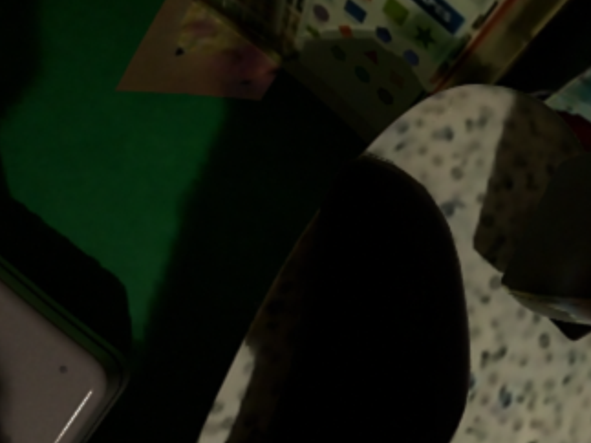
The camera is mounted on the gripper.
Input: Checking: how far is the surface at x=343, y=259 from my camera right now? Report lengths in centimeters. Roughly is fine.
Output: 21 cm
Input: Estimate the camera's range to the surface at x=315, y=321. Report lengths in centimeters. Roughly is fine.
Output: 20 cm
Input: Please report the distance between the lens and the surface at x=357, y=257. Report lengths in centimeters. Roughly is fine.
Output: 21 cm
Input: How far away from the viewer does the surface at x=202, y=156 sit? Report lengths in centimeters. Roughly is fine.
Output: 99 cm
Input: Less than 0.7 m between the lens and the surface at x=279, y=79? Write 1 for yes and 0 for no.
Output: 0
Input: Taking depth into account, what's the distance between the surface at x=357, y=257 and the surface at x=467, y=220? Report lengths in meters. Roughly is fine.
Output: 0.11 m
